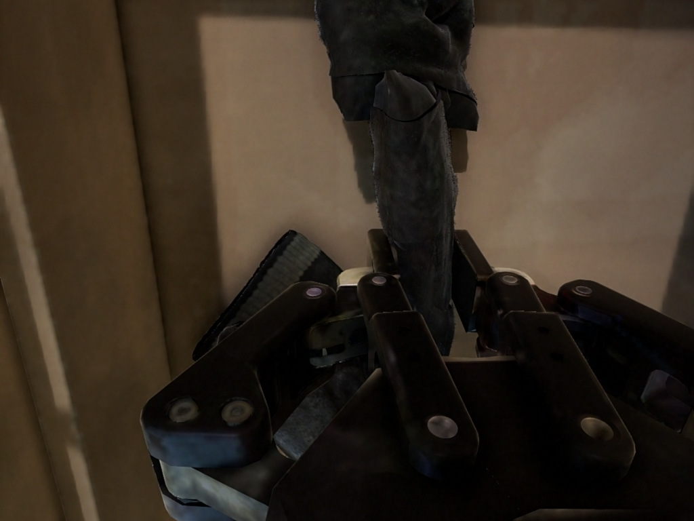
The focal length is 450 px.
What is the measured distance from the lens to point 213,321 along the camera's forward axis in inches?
8.20

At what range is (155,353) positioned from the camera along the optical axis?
0.190 metres

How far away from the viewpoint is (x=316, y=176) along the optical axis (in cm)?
19.4

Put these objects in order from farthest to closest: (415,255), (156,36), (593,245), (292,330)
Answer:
(593,245) > (156,36) > (415,255) > (292,330)

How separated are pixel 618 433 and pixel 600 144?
17.7 cm

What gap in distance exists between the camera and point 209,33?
0.170m

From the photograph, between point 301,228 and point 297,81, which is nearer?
point 297,81

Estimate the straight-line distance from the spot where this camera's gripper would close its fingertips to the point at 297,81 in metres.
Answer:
0.082

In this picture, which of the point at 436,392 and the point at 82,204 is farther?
the point at 82,204

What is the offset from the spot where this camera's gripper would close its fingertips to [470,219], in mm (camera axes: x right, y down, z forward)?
(32, -16, 40)

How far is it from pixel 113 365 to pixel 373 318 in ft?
0.289

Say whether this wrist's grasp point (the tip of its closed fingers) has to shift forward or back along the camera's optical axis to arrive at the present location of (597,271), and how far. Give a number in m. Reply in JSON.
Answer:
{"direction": "forward", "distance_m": 0.062}

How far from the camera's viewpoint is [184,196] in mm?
188

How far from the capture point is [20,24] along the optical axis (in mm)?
97

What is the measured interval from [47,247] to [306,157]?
4.31 inches

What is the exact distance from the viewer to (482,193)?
0.210 meters

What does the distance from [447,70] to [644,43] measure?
0.111 metres

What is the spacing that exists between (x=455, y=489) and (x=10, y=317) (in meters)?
0.102

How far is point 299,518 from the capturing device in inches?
2.69

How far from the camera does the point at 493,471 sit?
0.246 feet

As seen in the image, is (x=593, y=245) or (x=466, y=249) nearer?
(x=466, y=249)

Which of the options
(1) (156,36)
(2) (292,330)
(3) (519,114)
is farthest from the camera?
(3) (519,114)

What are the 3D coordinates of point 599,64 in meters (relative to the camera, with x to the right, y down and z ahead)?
(0.111, -0.086, 0.199)

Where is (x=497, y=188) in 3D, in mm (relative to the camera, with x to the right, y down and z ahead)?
(70, -33, 210)

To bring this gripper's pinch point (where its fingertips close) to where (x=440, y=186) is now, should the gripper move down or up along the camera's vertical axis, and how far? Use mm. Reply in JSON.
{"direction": "up", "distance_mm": 19}

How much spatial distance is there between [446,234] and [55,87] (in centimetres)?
11.6

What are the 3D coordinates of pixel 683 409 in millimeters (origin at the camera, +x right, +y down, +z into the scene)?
(82, 36, 111)
